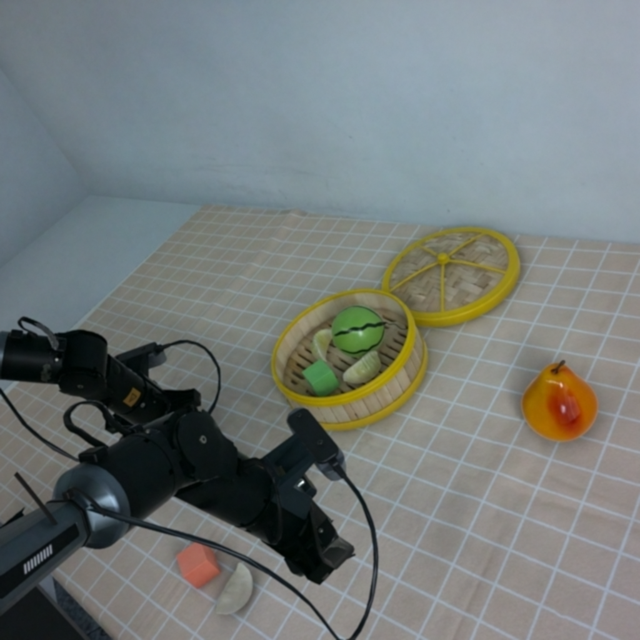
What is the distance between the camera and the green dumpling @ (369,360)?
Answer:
84.1 cm
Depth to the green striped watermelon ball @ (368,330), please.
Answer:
83.7 cm
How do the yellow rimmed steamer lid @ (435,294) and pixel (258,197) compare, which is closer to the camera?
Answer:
the yellow rimmed steamer lid @ (435,294)
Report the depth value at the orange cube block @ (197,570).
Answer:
72.9 cm
